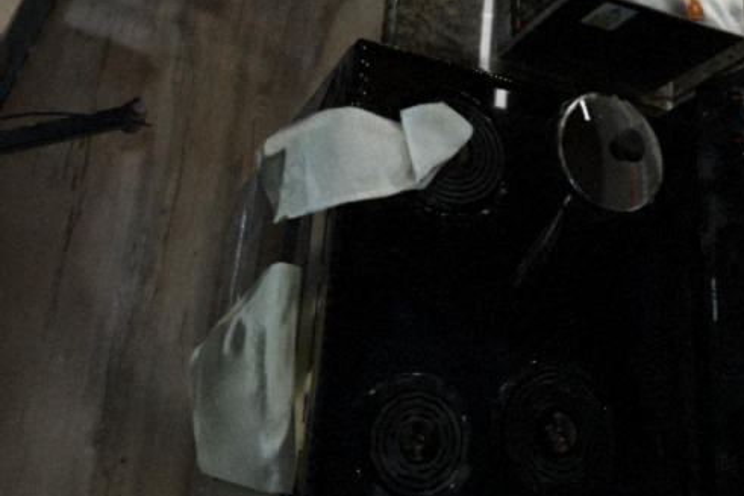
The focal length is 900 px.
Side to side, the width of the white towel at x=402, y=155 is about 0.14 m.
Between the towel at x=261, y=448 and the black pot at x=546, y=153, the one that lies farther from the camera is the black pot.
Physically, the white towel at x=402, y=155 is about 0.34 m in length.
